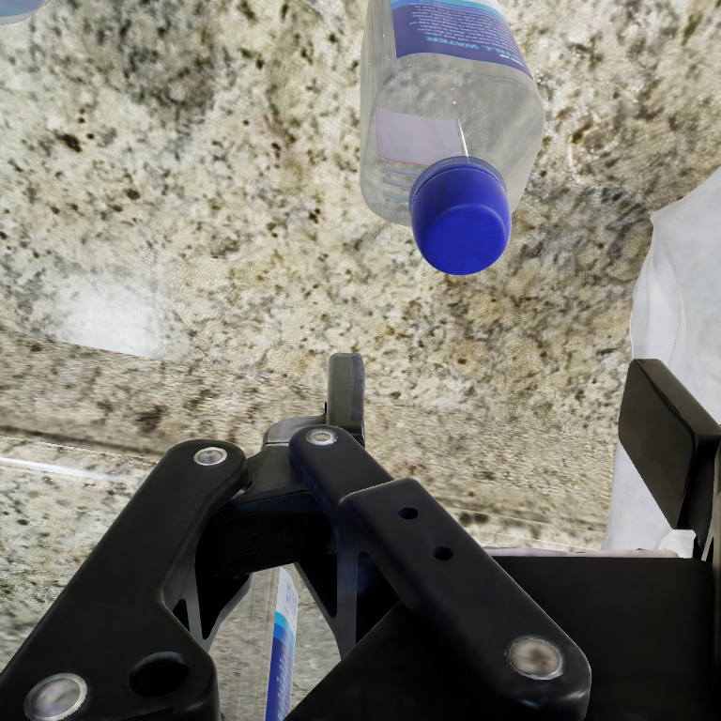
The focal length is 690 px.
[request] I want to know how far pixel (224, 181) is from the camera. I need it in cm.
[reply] 40.0 cm
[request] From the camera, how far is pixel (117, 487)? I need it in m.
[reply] 0.413 m
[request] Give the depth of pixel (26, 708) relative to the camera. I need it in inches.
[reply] 2.8 in
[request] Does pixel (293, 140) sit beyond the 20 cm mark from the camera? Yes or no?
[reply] Yes
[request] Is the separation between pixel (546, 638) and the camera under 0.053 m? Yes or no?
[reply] No
